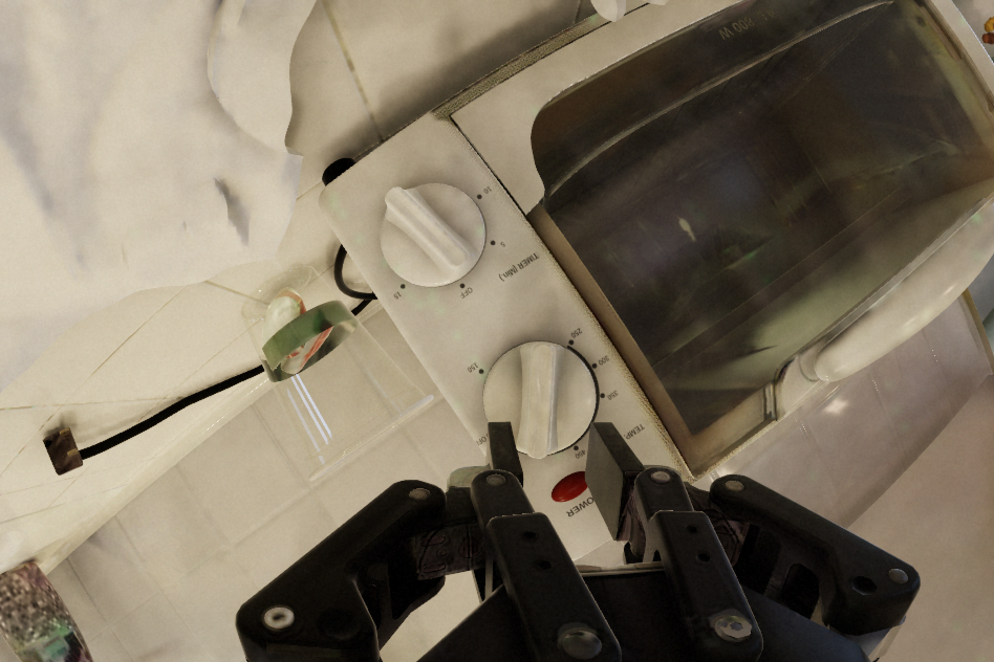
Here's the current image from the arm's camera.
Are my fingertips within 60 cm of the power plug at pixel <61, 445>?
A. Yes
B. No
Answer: A. Yes
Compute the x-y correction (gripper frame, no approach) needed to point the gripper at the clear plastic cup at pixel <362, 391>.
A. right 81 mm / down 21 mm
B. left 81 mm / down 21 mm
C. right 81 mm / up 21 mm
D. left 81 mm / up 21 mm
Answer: B. left 81 mm / down 21 mm
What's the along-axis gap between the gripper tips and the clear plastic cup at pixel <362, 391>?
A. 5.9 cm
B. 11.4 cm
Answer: B. 11.4 cm
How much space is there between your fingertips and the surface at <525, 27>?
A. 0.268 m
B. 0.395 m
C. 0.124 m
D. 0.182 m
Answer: D. 0.182 m
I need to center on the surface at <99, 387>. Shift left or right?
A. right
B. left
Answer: B. left
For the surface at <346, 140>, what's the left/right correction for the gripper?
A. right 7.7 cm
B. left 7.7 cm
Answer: B. left 7.7 cm
